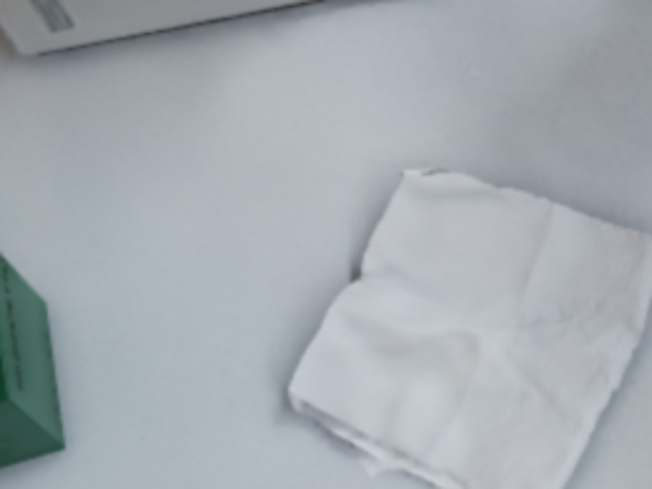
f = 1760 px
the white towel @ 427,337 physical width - 0.19 metres
